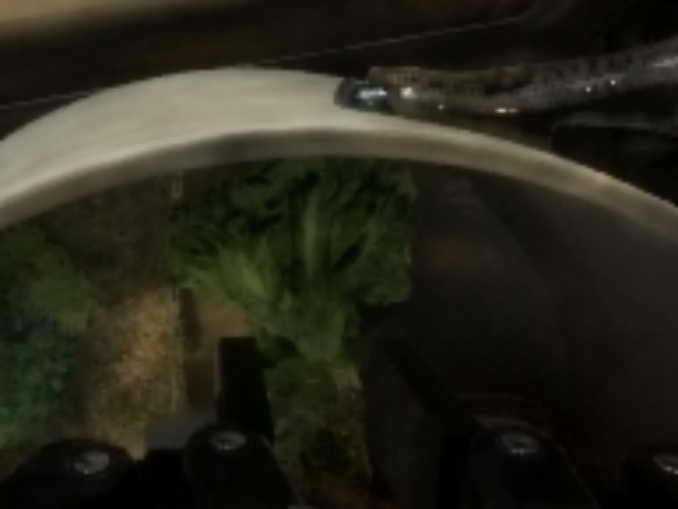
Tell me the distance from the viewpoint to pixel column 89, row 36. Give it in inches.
9.3 inches
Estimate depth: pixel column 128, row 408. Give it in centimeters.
20.3 centimeters
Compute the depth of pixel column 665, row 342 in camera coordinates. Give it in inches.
7.9 inches
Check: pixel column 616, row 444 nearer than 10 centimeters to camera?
no
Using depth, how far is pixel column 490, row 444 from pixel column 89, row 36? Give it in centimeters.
16.3 centimeters
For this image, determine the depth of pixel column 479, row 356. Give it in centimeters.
24.7 centimeters
